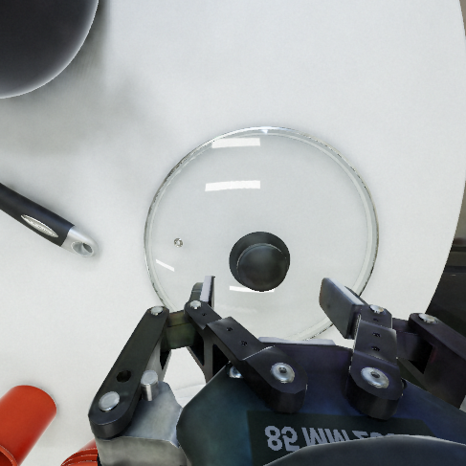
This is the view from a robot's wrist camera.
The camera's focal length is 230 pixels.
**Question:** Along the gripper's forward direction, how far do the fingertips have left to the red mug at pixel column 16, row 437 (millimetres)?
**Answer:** 31 millimetres

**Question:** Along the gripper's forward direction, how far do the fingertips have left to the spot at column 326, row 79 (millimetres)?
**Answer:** 98 millimetres

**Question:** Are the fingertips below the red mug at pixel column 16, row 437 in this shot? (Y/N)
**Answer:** N

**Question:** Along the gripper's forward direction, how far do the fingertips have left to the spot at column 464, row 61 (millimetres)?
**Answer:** 97 millimetres

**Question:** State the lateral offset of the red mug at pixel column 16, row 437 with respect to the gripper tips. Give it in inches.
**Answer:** left by 11.1 inches

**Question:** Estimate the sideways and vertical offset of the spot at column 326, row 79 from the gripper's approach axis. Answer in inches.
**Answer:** right by 2.3 inches, then up by 6.1 inches

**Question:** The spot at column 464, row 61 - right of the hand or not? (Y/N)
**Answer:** Y

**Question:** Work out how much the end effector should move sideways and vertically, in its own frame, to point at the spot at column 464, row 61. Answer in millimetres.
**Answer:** right by 172 millimetres, then up by 166 millimetres

